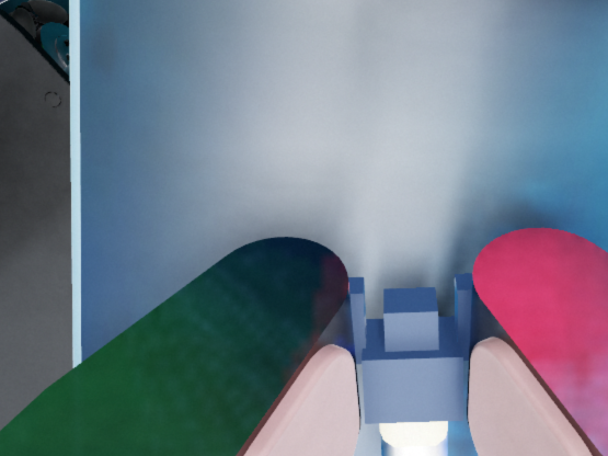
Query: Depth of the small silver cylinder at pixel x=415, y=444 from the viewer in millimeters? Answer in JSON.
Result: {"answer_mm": 148}
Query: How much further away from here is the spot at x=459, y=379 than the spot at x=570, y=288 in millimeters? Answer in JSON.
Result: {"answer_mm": 21}
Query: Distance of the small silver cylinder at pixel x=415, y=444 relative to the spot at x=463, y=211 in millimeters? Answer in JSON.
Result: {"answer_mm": 42}
